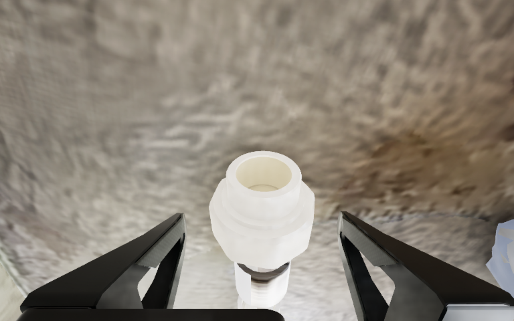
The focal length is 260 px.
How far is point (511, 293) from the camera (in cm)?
19.9
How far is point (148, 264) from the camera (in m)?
0.097
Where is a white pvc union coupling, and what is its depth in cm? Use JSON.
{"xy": [266, 219], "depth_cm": 13.7}
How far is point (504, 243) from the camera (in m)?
0.200
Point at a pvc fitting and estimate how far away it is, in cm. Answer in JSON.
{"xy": [276, 289], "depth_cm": 19.6}
